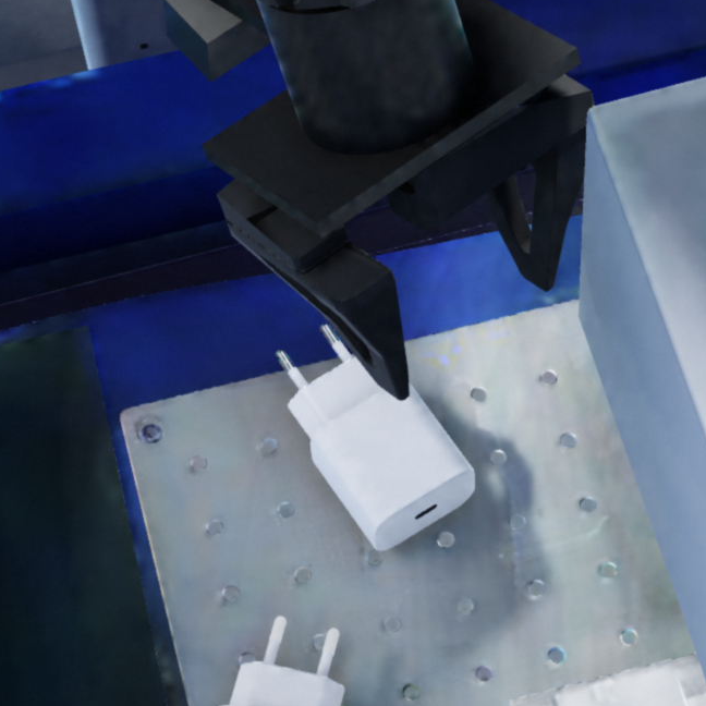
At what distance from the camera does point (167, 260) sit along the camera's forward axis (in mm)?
1230

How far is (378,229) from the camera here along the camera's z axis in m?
1.212

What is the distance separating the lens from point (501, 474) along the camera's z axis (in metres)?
1.070

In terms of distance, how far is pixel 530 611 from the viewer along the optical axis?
3.434 ft

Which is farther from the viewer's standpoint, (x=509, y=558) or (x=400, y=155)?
(x=509, y=558)

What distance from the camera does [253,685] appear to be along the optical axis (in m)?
1.016

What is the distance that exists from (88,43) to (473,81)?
0.431 m

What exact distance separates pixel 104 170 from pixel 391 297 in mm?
269

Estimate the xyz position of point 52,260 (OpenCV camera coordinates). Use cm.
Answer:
(-11.9, -3.6, 123.2)

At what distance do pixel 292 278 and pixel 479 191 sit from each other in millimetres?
64

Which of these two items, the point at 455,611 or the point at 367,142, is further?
the point at 455,611

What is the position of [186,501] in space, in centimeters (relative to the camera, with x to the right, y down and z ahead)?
(-5.7, 5.1, 107.0)

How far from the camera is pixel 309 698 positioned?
1013mm

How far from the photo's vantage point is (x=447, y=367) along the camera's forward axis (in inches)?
42.87

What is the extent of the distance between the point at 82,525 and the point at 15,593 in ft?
0.108

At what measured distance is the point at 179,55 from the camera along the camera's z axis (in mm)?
1223

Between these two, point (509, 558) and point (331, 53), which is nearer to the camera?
point (331, 53)
